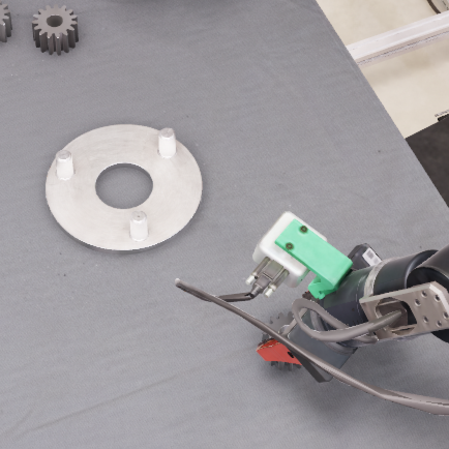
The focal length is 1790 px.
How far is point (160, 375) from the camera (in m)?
1.465
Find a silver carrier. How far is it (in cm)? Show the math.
Location: (86, 170)
Edges: (45, 189), (202, 189)
Apparent size = 202 - 45 = 157 px
Actual size ~ 13.7 cm
Depth = focal length * actual size / apparent size = 1790 * 13.7 / 157 = 156.2 cm
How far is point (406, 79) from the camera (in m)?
2.828
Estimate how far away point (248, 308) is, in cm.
150.4
